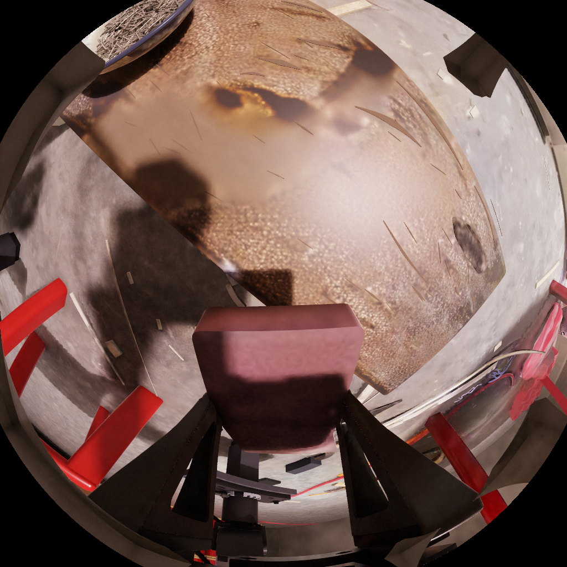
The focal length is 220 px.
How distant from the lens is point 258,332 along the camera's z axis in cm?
6.4

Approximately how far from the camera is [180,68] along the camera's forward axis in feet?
0.231

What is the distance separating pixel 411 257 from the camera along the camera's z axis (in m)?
0.121

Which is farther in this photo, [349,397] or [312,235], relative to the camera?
[312,235]

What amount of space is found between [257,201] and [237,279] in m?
0.044

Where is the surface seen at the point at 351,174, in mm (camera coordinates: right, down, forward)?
(36, -58, 102)

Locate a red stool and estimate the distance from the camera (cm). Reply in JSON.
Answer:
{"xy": [116, 441], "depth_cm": 18.1}

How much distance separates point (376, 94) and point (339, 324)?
125 millimetres

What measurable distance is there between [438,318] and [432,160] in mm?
117

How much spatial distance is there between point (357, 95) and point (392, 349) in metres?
0.173

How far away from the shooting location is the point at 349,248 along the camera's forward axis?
0.118 meters

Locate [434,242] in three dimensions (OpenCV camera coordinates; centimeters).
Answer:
(9.9, -2.7, 11.7)

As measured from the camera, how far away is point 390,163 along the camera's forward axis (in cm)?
9.9

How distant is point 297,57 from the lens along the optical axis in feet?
0.240

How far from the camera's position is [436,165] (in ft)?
0.321

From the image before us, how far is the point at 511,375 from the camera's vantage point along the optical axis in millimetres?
376

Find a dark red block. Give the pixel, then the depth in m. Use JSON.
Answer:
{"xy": [299, 377], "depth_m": 0.073}

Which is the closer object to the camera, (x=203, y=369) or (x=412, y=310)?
(x=203, y=369)

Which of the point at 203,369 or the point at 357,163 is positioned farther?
the point at 357,163
